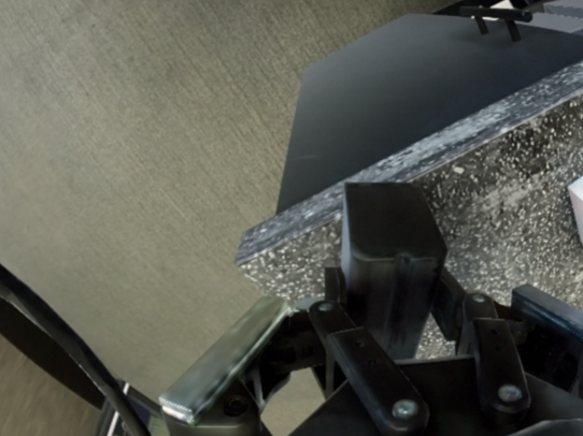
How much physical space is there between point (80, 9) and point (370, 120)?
3.544ft

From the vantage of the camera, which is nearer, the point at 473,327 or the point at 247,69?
the point at 473,327

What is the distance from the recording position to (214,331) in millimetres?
1594

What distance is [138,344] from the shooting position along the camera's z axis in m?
1.723

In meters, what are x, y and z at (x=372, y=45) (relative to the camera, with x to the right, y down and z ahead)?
(0.155, -0.335, 0.623)

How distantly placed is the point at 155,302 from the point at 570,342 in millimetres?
1635

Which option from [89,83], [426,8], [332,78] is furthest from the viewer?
[89,83]

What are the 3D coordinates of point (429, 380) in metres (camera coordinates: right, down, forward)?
(0.036, 0.043, 0.082)

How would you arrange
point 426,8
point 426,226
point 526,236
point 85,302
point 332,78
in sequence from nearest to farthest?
point 426,226 → point 526,236 → point 332,78 → point 426,8 → point 85,302

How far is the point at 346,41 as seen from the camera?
2.945 feet

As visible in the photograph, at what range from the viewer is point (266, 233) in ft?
0.736

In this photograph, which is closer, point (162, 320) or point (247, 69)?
point (247, 69)

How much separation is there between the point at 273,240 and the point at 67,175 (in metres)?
1.307

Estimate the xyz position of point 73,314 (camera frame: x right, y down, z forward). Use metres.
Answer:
(-1.187, 0.523, 1.649)

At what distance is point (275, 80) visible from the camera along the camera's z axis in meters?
0.973

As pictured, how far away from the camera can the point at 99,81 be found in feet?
3.238

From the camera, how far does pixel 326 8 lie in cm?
85.0

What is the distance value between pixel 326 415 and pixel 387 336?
0.088 meters

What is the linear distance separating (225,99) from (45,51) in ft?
2.249

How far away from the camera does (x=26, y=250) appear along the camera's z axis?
1.427 m

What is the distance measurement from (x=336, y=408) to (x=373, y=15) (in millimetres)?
1002

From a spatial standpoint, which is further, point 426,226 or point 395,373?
point 426,226

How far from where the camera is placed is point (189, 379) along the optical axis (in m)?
0.078
